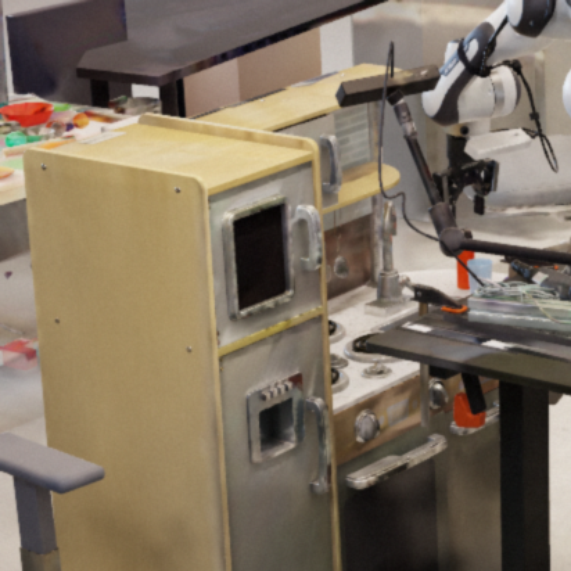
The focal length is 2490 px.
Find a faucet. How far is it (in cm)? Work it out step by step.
Location: (387, 252)
Edge pixels: (388, 201), (388, 271)
Size in the image = 271 - 201 = 70 px
Real size ≈ 12.8 cm
Distance = focal length * real size / size in the image = 2490 * 12.8 / 70 = 455.3 cm
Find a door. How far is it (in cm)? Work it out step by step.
Location: (277, 255)
Edge pixels: (262, 177), (271, 325)
Size in the image = sqrt((271 - 262)^2 + (325 - 177)^2) = 148 px
Real size ≈ 23.9 cm
Distance = focal length * real size / size in the image = 2490 * 23.9 / 148 = 402.1 cm
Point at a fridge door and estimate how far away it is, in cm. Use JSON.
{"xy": [264, 520], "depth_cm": 400.1}
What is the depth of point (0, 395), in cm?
590.1
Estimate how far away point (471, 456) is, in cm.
445.4
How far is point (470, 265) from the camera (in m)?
4.619
